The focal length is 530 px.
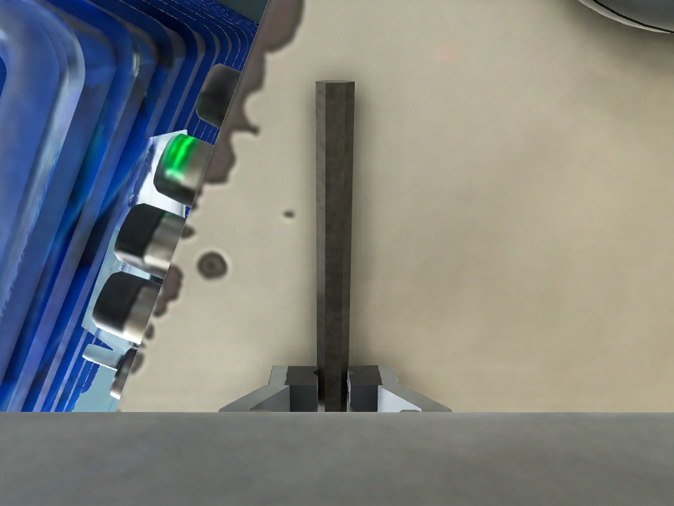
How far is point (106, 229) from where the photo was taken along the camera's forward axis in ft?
1.023

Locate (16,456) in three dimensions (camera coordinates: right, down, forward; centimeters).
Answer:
(-6.3, 4.0, 10.2)

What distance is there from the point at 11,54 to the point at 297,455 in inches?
5.59

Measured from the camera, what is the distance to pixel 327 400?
0.557 ft

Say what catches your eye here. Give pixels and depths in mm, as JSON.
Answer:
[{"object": "dark hexagonal bar", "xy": [331, 189], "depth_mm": 144}]

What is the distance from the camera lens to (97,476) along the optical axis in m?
0.097

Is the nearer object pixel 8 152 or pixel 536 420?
pixel 536 420

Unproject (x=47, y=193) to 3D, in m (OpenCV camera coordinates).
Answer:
(-0.117, -0.024, 0.211)

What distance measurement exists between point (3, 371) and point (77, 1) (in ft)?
0.612

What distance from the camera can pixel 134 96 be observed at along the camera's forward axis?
0.265 m

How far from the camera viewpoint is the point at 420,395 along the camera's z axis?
0.484ft

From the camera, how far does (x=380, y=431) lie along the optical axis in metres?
0.113

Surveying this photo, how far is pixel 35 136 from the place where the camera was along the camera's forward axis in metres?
0.164

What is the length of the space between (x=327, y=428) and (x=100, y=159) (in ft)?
0.586

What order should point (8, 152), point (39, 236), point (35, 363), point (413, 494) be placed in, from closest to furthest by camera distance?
point (413, 494)
point (8, 152)
point (39, 236)
point (35, 363)

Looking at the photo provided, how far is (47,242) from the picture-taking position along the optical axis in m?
0.241

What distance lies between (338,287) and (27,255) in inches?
5.85

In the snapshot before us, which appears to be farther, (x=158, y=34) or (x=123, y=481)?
(x=158, y=34)
